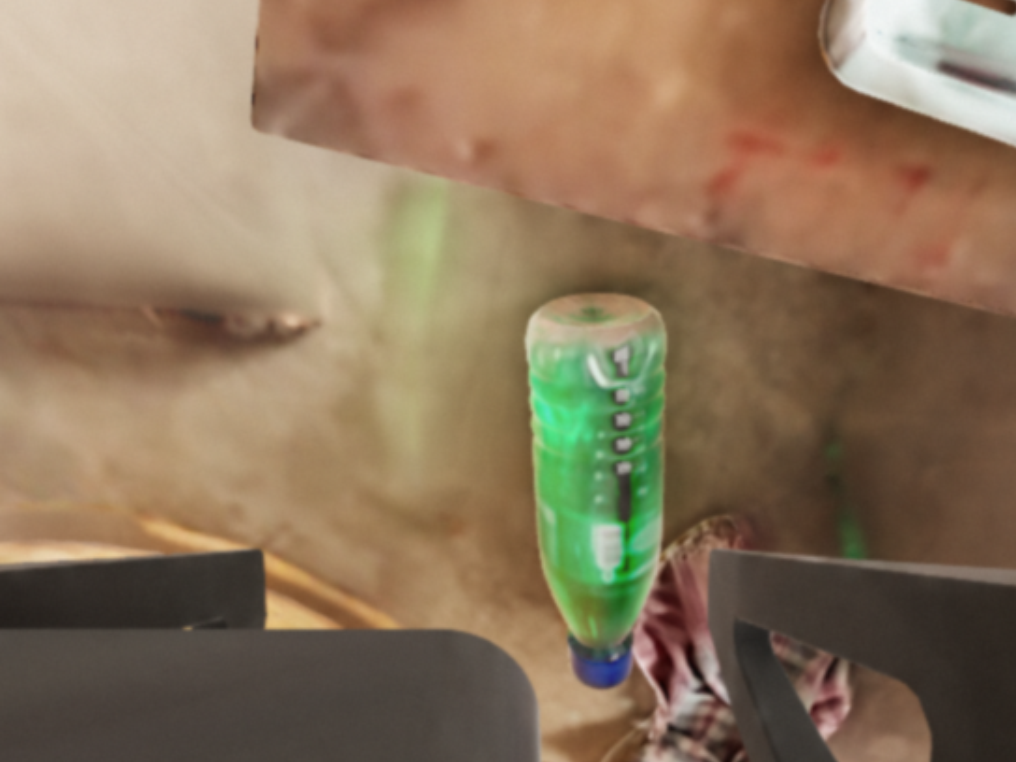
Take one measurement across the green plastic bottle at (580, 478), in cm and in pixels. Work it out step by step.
Actual size ≈ 5.0 cm
Edge pixels: (534, 478), (662, 478)
Size in the image = 662 − 534 = 128 px
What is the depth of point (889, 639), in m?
0.061
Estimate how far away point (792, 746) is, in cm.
8.8
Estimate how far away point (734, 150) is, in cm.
17.3
